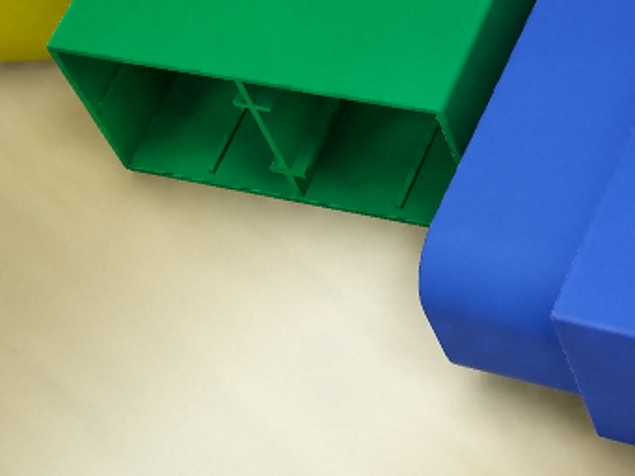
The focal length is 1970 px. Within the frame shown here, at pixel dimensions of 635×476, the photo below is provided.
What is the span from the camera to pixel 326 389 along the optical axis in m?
0.27

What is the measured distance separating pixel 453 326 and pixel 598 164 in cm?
2.7

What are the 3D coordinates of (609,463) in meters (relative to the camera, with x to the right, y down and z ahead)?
(0.038, 0.029, 0.253)

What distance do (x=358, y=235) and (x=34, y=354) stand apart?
0.167 ft

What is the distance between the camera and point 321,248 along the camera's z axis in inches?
11.29

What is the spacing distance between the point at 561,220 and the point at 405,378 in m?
0.04

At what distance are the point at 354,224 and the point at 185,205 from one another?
0.092 feet

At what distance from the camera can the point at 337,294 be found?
281 mm

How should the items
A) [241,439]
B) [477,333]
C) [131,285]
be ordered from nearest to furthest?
[477,333]
[241,439]
[131,285]

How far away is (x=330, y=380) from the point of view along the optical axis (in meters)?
0.27

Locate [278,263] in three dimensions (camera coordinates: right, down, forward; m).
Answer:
(-0.006, 0.004, 0.288)

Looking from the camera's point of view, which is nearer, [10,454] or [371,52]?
[371,52]

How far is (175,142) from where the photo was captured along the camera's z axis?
11.97 inches

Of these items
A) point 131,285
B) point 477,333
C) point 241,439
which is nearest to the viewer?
point 477,333

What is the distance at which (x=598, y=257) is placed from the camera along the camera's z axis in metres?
0.23

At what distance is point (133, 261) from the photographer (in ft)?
0.97

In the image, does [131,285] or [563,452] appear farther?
[131,285]

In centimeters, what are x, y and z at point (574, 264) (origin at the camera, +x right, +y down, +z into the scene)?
(3.1, 0.3, 23.4)

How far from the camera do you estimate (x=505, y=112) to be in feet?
0.82

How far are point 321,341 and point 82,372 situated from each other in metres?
0.04

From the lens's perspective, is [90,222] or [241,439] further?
[90,222]

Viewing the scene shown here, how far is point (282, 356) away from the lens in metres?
0.28
